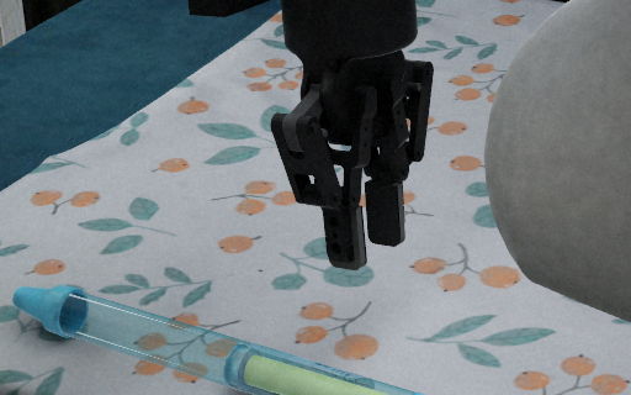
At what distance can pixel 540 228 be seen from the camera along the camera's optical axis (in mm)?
542

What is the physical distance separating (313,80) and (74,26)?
671mm

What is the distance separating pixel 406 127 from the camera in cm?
103.3

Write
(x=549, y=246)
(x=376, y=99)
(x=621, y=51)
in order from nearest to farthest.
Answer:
(x=621, y=51) < (x=549, y=246) < (x=376, y=99)

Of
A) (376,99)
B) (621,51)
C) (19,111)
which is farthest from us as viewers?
(19,111)

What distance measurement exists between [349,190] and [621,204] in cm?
48.6

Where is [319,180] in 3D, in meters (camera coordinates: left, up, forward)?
(-0.002, 0.009, 0.978)

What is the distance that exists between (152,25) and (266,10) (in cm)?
10.5

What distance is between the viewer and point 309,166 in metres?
0.975

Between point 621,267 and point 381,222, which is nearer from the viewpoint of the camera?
point 621,267

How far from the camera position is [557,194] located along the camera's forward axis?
1.746 feet

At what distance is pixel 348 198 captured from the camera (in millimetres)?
1001

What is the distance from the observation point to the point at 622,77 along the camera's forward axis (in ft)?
1.668

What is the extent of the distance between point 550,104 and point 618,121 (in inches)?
1.05

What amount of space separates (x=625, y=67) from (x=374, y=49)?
469 millimetres

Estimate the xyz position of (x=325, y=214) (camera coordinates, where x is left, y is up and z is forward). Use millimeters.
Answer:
(-6, -9, 1013)

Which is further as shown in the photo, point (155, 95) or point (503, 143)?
point (155, 95)

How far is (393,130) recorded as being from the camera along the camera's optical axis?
1.025 m

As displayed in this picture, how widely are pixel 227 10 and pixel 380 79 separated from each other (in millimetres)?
95

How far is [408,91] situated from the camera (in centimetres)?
105.5

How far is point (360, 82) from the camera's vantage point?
3.276 ft

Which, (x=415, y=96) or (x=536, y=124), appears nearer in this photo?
(x=536, y=124)

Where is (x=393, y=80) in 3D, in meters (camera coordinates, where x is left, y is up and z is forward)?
(-0.044, 0.066, 1.011)
